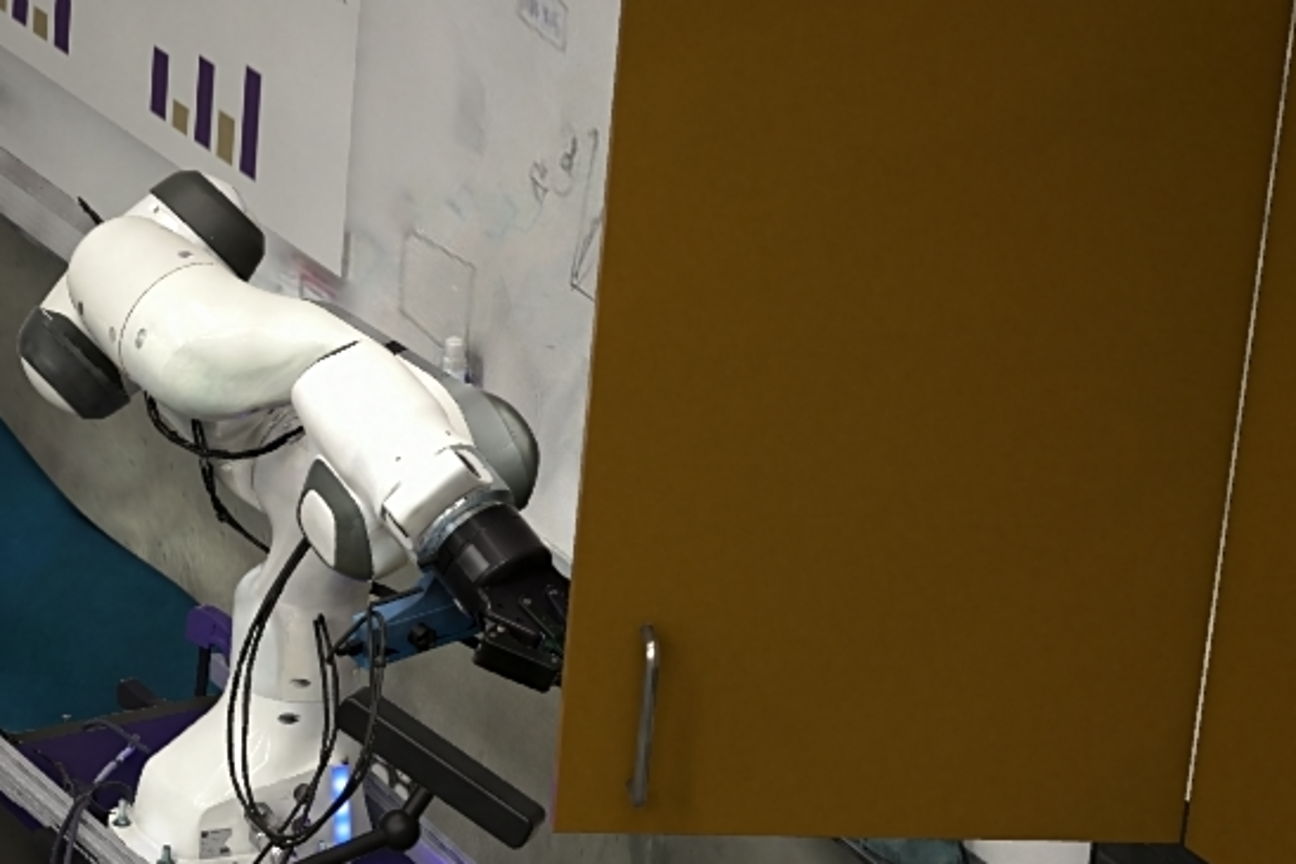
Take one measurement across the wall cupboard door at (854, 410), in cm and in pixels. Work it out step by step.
Actual span ~ 45.5 cm
Opposite edges: (587, 387), (1234, 443)
Apparent span = sqrt((1234 - 587)**2 + (443 - 387)**2) = 649 px
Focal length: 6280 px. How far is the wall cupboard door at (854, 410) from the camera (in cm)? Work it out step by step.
Depth = focal length * actual span / apparent span = 6280 * 45.5 / 649 = 440.3 cm
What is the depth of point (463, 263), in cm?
615.8
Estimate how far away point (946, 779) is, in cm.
445.1
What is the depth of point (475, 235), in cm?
612.9
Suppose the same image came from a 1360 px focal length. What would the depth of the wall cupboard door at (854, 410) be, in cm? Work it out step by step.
Depth = focal length * actual span / apparent span = 1360 * 45.5 / 649 = 95.3 cm
